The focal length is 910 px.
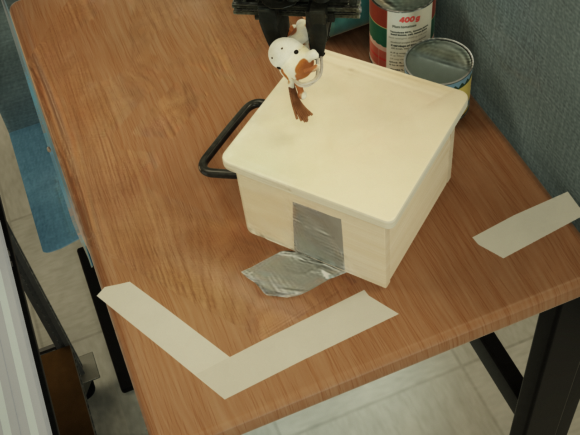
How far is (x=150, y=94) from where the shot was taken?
35.94 inches

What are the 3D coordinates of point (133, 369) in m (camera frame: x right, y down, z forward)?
(-0.123, 0.120, 0.722)

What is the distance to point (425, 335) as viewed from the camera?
0.717 m

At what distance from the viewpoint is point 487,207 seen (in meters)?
0.791

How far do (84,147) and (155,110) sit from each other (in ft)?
0.257

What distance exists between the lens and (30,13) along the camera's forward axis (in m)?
1.009

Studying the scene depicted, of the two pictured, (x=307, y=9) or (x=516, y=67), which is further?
(x=516, y=67)

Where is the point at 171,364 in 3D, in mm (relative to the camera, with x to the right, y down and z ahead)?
(-93, 116, 720)

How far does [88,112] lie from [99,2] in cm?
17.1

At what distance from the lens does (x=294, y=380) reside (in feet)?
2.303

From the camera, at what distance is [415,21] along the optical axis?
0.847 meters

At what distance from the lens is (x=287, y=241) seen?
77.1 cm

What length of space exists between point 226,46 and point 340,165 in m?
0.304

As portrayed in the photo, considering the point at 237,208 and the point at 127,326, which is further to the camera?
the point at 237,208

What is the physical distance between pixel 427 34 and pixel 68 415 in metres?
0.732

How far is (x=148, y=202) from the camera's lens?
82.5 centimetres

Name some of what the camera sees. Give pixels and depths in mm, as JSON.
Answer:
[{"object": "wooden cabinet", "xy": [334, 209], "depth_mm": 684}, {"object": "white brown toy", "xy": [300, 62], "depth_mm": 690}]

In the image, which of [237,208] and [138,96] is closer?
[237,208]
